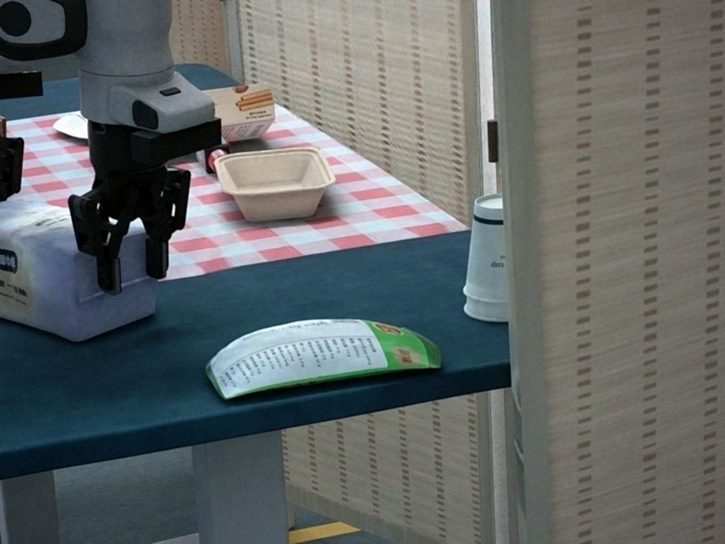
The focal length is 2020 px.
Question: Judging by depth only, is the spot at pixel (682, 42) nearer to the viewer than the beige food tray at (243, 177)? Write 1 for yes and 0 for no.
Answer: 1

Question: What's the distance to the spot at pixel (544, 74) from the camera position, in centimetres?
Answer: 165 cm.

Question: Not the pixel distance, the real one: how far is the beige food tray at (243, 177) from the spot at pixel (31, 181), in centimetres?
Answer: 28 cm.

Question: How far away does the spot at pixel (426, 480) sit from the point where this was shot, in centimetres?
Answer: 297 cm.

